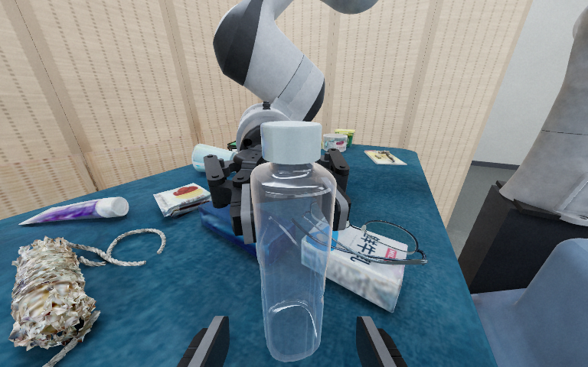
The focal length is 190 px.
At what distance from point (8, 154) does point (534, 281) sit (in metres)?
1.43

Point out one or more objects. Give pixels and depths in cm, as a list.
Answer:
- clear plastic water bottle [303, 254]: 10.4 cm
- metal eyeglasses [400, 244]: 19.4 cm

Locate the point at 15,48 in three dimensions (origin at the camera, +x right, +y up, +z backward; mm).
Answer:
(-910, 442, -610)

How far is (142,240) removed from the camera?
279 millimetres

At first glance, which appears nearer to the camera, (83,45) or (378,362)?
(378,362)

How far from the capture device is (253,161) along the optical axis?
15.1 cm

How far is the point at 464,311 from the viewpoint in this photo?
0.603ft

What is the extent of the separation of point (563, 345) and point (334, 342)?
0.35 m

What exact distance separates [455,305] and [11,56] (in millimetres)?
1278

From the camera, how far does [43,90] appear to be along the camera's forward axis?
2.196 ft

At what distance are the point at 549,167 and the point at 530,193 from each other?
5.4 cm

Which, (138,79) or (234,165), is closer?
(234,165)

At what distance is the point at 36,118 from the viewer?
2.188 ft

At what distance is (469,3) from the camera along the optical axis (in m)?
0.92

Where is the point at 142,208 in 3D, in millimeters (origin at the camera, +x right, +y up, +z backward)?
(-296, -49, -365)

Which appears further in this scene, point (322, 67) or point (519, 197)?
point (322, 67)

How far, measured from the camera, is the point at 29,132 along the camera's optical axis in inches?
25.96

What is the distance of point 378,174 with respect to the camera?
0.54 m
